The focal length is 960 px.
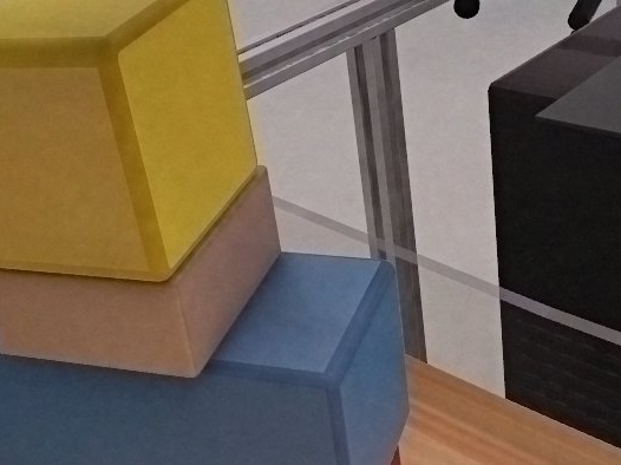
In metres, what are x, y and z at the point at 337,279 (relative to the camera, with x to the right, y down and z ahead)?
(0.004, 0.006, 0.133)

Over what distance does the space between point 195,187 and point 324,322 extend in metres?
0.03

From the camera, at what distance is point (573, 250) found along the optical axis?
51.6 centimetres

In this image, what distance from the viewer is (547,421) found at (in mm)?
188

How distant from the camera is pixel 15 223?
0.11m

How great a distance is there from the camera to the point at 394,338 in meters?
0.14

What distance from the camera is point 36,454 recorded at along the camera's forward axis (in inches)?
5.57

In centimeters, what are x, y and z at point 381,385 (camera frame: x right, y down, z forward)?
(1.0, 2.0, 13.3)

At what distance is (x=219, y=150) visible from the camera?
119mm

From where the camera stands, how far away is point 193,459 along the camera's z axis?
0.427 feet

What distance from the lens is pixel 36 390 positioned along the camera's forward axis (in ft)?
0.44
